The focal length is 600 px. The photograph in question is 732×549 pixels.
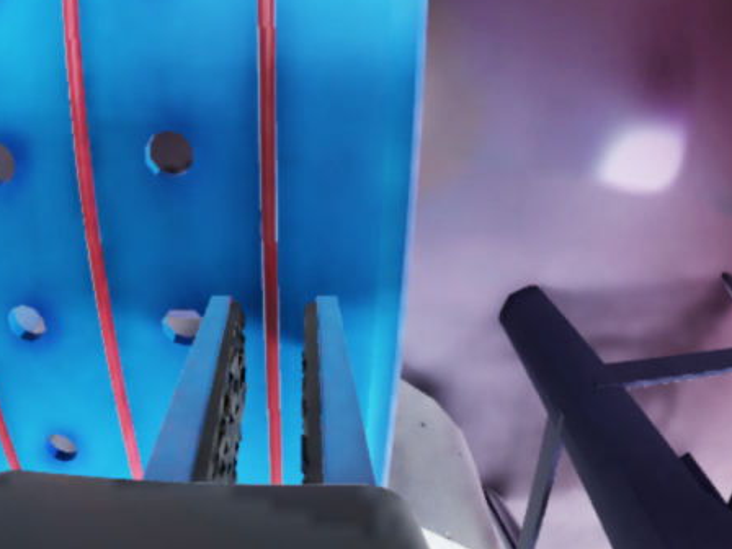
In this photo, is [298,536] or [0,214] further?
[0,214]

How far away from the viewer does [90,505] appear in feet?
0.077

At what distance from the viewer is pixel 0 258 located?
12.5cm

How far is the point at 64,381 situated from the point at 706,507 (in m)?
0.457

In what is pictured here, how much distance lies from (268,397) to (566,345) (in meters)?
0.493

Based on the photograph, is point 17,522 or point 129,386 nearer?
point 17,522

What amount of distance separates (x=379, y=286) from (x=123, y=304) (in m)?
0.061

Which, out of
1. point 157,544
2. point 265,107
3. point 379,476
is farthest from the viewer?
point 379,476

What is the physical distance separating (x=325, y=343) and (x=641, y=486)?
427mm

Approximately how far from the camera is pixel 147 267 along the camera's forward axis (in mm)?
130

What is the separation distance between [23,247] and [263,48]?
0.073m

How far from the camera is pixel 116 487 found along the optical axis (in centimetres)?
2.6

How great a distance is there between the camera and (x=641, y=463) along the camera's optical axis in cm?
44.5

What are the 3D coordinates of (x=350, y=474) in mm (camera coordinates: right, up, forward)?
(-2, -26, 76)

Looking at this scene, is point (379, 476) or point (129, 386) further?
point (379, 476)

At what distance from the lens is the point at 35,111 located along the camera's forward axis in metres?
0.112

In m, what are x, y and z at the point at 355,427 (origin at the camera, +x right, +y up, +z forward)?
(-0.001, -0.022, 0.085)

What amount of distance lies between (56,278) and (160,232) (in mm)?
30

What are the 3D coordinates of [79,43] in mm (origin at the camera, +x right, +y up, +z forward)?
(-57, 47, 106)

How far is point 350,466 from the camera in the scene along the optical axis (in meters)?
0.078

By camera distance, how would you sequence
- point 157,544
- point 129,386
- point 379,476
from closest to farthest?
point 157,544 → point 129,386 → point 379,476

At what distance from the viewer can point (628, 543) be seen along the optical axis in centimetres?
41.6

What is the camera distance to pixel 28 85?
0.359ft
